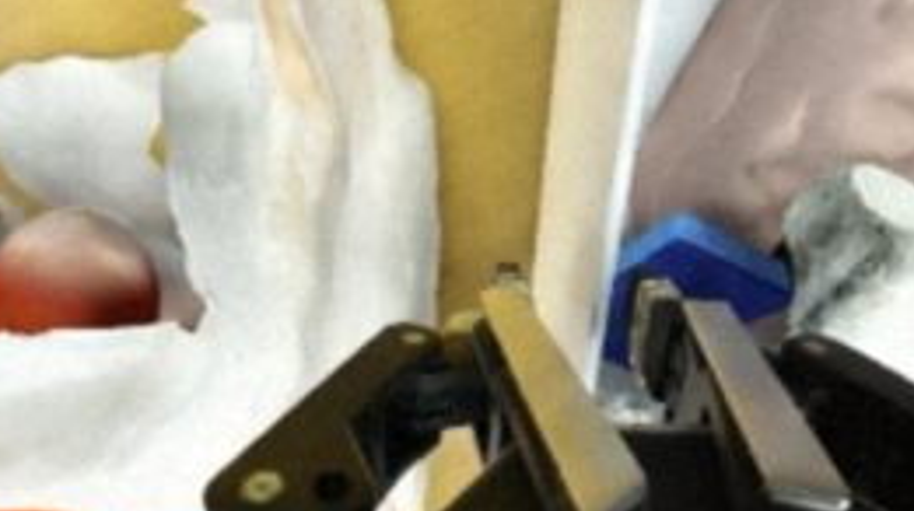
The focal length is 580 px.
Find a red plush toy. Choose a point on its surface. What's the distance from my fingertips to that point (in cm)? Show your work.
Where the fingertips would meet: pixel (573, 292), depth ≈ 17.2 cm
Red plush toy: pixel (85, 281), depth ≈ 24.2 cm
Ahead = object depth − fingertip depth = 24.2 − 17.2 = 7.0 cm
Right of the fingertips ≈ -19.1 cm
Down from the fingertips ≈ -0.8 cm
Distance = √(ahead² + right² + down²) = √(7.0² + (-19.1)² + (-0.8)²) = 20.4 cm
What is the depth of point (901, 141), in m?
0.200
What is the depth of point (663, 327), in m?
0.138
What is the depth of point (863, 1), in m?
0.192
